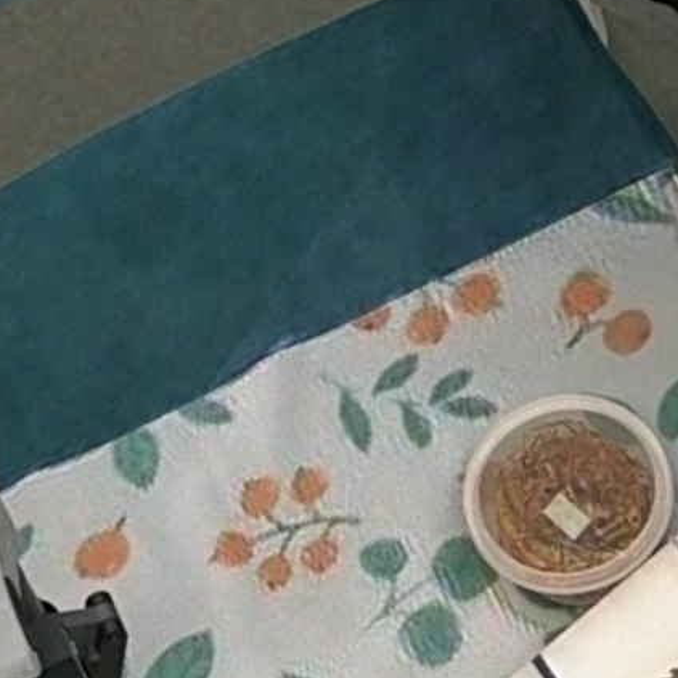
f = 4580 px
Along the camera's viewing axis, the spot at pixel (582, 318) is 2.18 metres out.
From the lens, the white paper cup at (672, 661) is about 2.04 metres away.
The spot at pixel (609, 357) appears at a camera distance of 2.17 metres.
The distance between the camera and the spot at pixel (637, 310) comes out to 2.18 metres.
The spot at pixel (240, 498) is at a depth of 2.18 metres.
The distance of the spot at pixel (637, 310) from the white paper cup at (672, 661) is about 0.21 metres.
